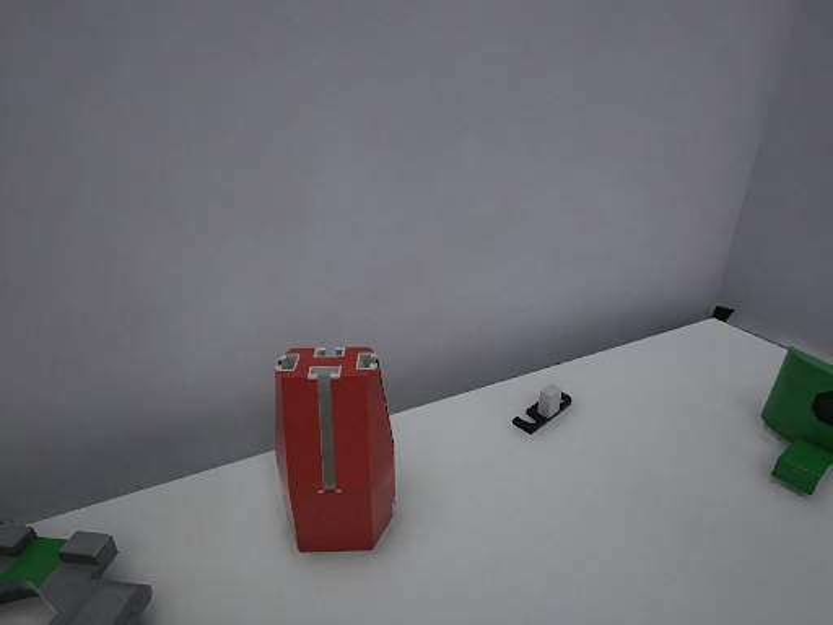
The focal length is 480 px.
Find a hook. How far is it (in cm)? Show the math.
Pixel: (542, 417)
Endpoints: (524, 429), (561, 392)
Span in pixels = √((561 - 524)² + (429 - 392)²) = 52 px
Actual span ≈ 3.6 cm
Depth = focal length × actual span / span in pixels = 480 × 3.6 / 52 = 33.2 cm
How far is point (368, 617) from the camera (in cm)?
20.9
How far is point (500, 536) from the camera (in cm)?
24.6
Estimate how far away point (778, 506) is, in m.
0.263
